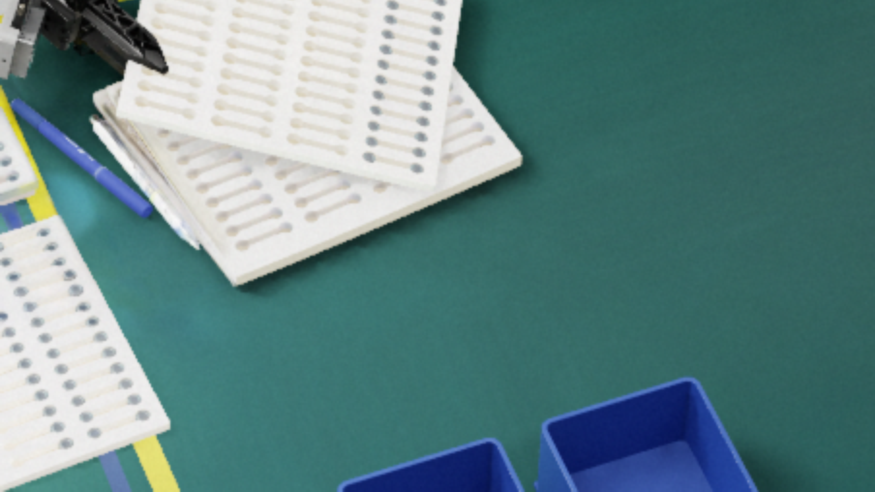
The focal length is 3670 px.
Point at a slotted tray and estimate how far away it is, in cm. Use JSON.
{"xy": [376, 28], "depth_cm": 283.0}
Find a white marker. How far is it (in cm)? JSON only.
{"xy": [128, 161], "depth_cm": 276.4}
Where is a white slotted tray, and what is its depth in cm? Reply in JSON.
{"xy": [22, 419], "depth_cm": 260.5}
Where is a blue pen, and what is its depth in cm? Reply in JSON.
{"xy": [80, 155], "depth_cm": 276.5}
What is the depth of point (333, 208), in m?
2.741
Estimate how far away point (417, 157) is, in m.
2.757
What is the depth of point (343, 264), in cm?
272.4
